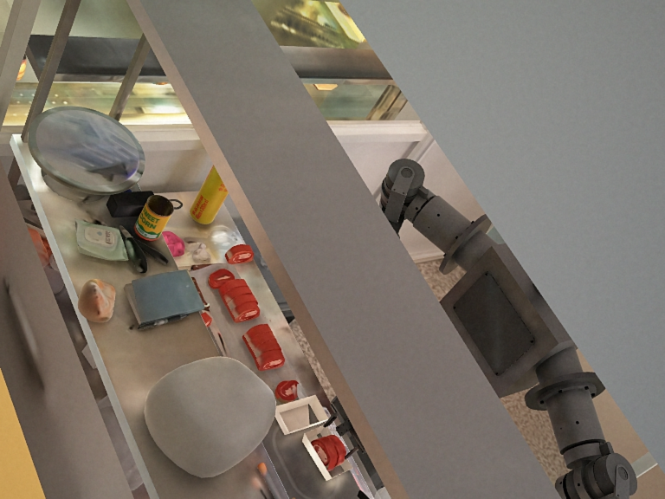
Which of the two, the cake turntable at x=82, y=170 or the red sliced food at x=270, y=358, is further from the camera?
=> red sliced food
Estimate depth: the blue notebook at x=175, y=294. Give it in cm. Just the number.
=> 229
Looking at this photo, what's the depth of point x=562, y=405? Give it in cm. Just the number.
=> 228
